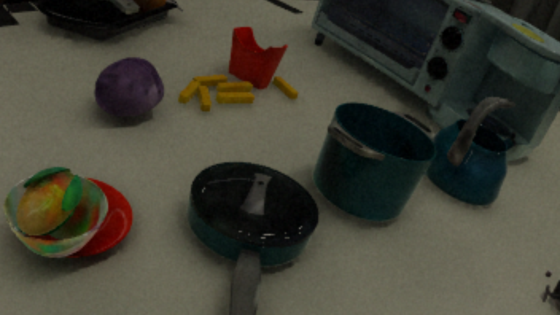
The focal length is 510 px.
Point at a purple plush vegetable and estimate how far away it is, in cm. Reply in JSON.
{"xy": [116, 96], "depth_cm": 48.3}
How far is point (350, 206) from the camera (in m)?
0.50
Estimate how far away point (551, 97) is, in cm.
71.6
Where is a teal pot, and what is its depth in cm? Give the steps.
Pixel: (377, 142)
Opposite edges: (322, 144), (421, 179)
Apparent size = sqrt((421 - 322)**2 + (179 - 144)**2) = 105 px
True size ~ 10.6 cm
Depth = focal length * true size / apparent size = 510 * 10.6 / 105 = 51.5 cm
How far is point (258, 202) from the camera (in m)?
0.41
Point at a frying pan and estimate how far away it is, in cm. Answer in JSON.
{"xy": [244, 311], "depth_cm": 33.8}
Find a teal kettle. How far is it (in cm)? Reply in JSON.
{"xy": [484, 163], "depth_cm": 59.0}
